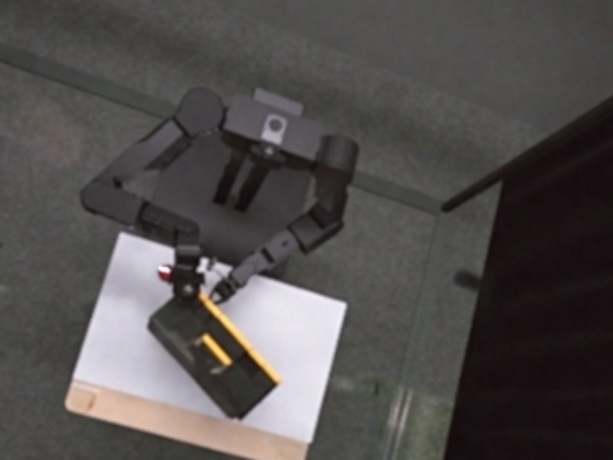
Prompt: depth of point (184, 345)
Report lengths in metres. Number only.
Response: 1.96

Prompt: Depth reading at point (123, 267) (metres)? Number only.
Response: 2.28

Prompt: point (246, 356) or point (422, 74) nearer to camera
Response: point (246, 356)

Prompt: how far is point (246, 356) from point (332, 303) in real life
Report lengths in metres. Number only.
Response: 0.51

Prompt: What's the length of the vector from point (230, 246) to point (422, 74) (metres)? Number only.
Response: 1.42

